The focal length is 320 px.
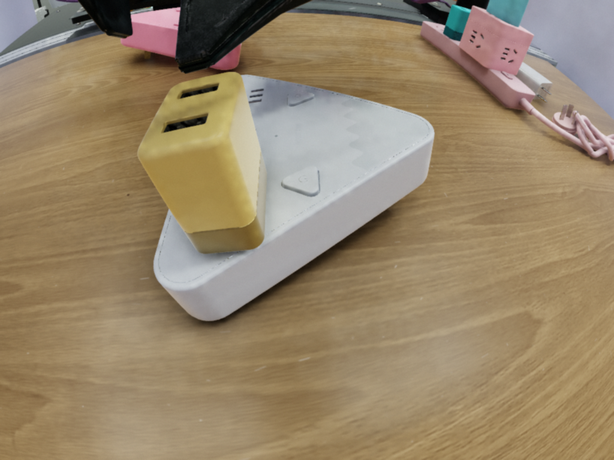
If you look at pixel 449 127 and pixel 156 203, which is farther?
pixel 449 127

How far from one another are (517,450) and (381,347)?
84 millimetres

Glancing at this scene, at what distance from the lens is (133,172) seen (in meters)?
0.170

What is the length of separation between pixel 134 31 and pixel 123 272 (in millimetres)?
243

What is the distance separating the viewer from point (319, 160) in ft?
0.416

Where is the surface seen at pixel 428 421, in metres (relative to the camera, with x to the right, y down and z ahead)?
(0.049, 0.077, 0.105)

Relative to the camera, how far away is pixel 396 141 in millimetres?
130

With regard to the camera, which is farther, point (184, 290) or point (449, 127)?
point (449, 127)

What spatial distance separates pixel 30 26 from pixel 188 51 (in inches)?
32.15

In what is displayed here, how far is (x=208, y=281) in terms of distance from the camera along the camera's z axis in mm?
100

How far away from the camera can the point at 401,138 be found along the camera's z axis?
13.1cm

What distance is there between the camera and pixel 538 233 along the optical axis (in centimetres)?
17.4

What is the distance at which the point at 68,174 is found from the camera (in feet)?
0.540

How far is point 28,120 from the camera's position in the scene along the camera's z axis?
0.201m

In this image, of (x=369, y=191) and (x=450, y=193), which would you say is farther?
(x=450, y=193)

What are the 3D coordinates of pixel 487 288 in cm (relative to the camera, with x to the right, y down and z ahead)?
(9.4, 3.0, 14.5)

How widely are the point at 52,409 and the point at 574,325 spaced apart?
10.54 inches
